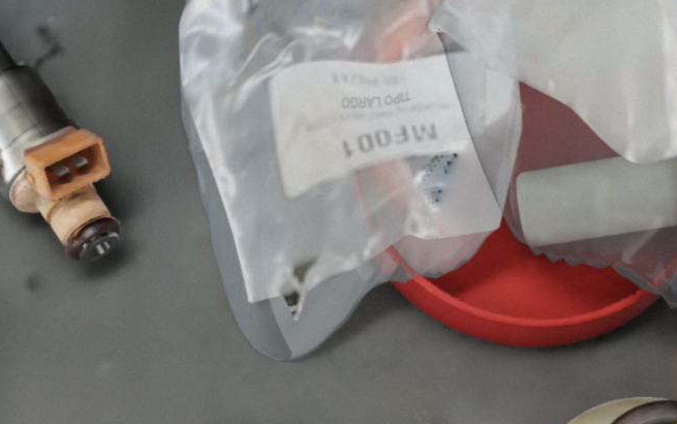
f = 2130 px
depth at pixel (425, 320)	20.3 inches
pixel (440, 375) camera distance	20.1 inches
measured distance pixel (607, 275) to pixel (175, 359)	4.2 inches
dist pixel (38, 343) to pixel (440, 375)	3.8 inches
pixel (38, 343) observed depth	20.1 inches
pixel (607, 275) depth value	20.4 inches
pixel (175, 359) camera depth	20.1 inches
